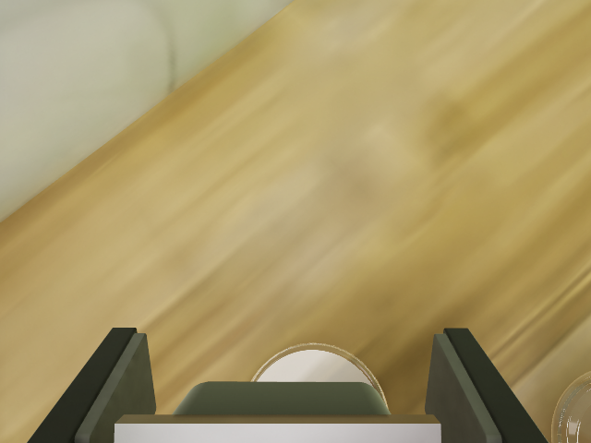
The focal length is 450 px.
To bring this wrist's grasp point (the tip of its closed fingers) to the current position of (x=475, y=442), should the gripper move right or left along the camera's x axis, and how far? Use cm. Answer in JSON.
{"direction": "right", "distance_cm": 3.9}

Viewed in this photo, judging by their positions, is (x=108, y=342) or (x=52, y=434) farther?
(x=108, y=342)

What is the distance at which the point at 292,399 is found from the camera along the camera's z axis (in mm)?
48

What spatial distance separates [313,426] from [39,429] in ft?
0.254

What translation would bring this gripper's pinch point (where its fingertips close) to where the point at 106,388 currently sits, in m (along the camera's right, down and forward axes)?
(-0.041, -0.005, -0.025)

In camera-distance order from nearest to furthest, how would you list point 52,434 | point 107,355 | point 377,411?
1. point 377,411
2. point 52,434
3. point 107,355

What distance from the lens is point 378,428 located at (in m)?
0.037

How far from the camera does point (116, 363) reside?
0.109m

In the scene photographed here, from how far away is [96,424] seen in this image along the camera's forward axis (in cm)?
9.1

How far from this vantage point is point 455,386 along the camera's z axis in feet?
0.344

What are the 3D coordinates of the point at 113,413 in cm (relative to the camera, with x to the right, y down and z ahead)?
(-4.1, 4.3, 9.9)

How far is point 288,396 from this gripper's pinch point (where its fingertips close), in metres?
0.081

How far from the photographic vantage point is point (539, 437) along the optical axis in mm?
87

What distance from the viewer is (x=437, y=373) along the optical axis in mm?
118

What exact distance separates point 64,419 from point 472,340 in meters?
0.097

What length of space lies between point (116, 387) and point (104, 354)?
1.2 centimetres

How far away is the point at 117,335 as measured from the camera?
0.389ft

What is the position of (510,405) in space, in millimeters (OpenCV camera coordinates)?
(46, 39, 95)

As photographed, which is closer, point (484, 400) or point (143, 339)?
point (484, 400)

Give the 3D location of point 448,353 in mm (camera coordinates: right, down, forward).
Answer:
(39, 33, 112)

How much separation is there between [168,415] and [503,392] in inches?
3.35

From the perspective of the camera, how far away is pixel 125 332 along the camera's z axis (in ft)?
0.392

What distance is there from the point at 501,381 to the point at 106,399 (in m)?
0.089

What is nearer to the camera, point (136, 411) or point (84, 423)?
point (84, 423)

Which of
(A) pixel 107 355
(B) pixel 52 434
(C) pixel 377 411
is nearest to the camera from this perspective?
(C) pixel 377 411
